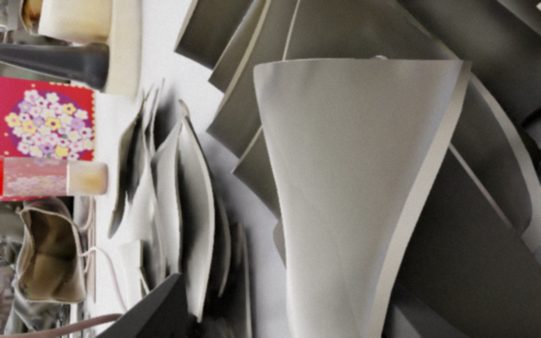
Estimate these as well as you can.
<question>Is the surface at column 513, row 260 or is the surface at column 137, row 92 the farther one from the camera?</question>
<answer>surface at column 137, row 92</answer>
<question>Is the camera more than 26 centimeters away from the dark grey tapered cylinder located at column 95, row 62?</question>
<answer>Yes.</answer>
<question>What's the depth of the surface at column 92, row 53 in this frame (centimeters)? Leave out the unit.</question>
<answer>56.1</answer>
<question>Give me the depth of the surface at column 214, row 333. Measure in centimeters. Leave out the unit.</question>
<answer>30.9</answer>
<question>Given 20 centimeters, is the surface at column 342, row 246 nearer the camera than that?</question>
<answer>Yes.</answer>
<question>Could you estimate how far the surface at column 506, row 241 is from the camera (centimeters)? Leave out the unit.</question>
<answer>11.2</answer>
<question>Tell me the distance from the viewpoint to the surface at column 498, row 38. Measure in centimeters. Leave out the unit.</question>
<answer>12.7</answer>
